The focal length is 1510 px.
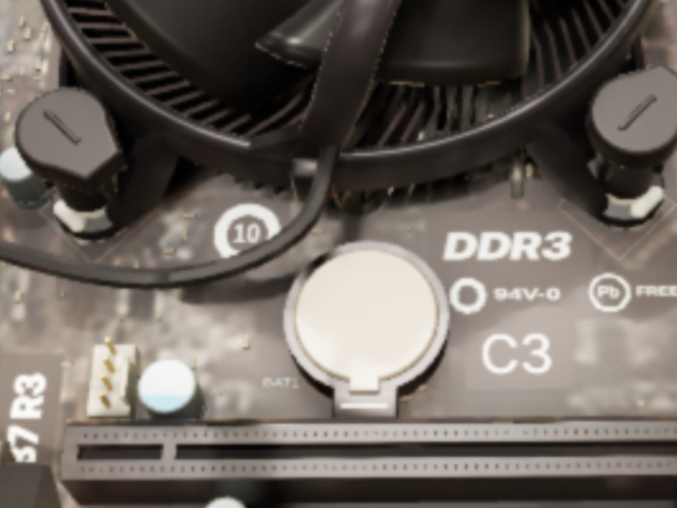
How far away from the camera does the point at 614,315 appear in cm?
20.8

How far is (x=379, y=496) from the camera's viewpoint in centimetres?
19.7

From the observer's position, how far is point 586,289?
0.210 meters

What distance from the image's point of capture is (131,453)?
0.196 meters

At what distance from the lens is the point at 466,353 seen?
208 millimetres

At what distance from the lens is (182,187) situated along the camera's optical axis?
0.728 feet

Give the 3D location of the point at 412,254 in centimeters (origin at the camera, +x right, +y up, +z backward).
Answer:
(1.0, 0.0, -20.9)

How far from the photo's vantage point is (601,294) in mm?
210

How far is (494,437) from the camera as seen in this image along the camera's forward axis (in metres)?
0.191

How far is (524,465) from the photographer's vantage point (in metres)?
0.189
